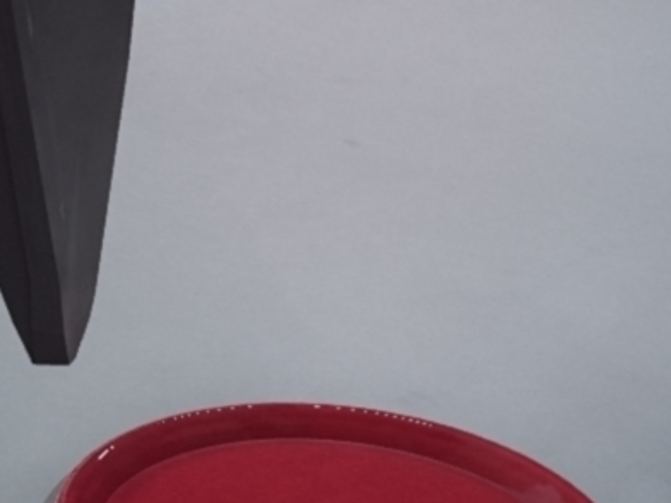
Verify: the point at <23, 125> has smaller depth from the camera than the point at <534, 336>.
Yes
When you look at this photo, can you tell me which of the two, the point at <625, 308> or the point at <344, 431>, is positioned farther away from the camera that took it?
The point at <625, 308>
Camera distance of the point at <442, 502>?
31.1 centimetres
Is the point at <148, 147> nearer than 120 centimetres to the camera or not?
Yes
What is the depth value of the point at <618, 497>?
34.8 centimetres
